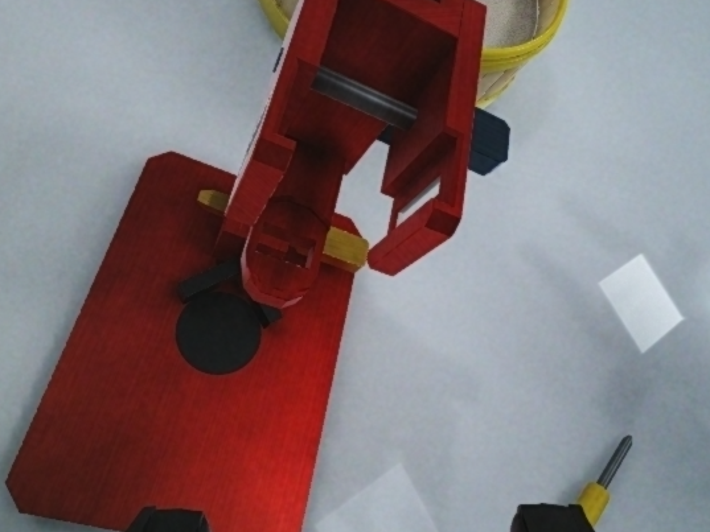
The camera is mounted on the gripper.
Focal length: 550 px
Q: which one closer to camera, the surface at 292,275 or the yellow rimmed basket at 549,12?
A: the surface at 292,275
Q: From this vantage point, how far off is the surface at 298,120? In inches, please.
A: about 6.4 in
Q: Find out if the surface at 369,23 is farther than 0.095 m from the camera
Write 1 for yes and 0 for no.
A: 1
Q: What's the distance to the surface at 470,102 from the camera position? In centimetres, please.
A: about 11.8 cm
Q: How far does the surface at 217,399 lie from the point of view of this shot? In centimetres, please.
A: about 24.9 cm
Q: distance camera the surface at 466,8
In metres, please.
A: about 0.128 m
